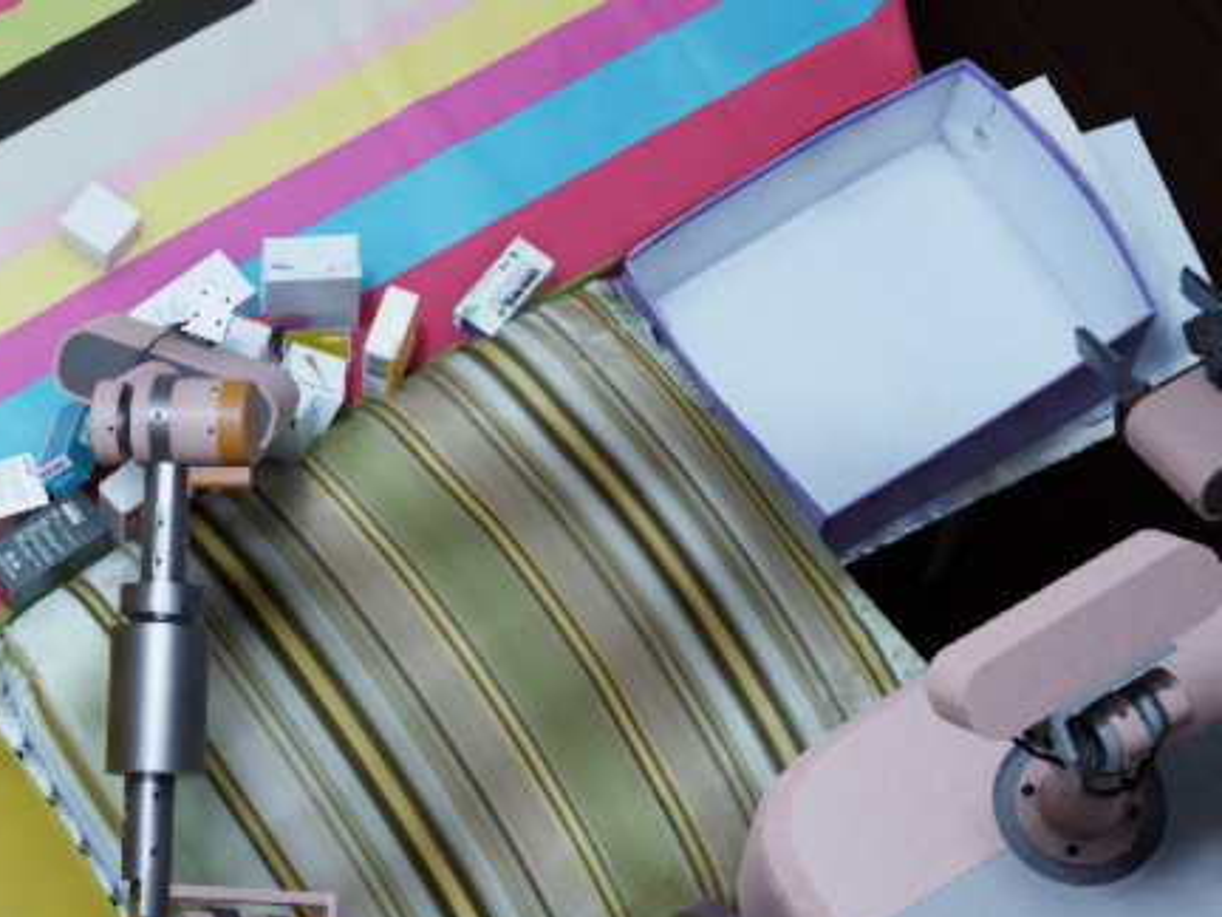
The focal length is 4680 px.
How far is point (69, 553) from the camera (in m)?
3.112
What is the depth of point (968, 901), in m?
2.425
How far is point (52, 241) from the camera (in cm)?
324.4
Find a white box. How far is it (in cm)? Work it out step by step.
Position in the image: (318, 298)
Edges: (260, 283), (361, 283)
Size in the image = 361 − 260 = 101 px
Real size ≈ 6.9 cm
Depth = focal length × real size / size in the image = 4680 × 6.9 / 101 = 319.7 cm
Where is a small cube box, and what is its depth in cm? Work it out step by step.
Position in the image: (111, 230)
Edges: (70, 206), (130, 249)
Size in the image = √((130 − 70)² + (249 − 206)²) = 74 px
Real size ≈ 5.1 cm
Depth = focal length × real size / size in the image = 4680 × 5.1 / 74 = 322.5 cm
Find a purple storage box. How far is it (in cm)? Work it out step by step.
Position in the image: (892, 324)
Edges: (803, 139), (1001, 461)
Size in the image = √((1001 − 803)² + (461 − 139)²) = 378 px
Real size ≈ 26.5 cm
Depth = focal length × real size / size in the image = 4680 × 26.5 / 378 = 328.1 cm
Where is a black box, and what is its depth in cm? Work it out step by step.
Position in the image: (41, 561)
Edges: (27, 521), (64, 578)
Size in the image = √((64 − 27)² + (578 − 521)²) = 68 px
Real size ≈ 4.7 cm
Depth = focal length × real size / size in the image = 4680 × 4.7 / 68 = 323.5 cm
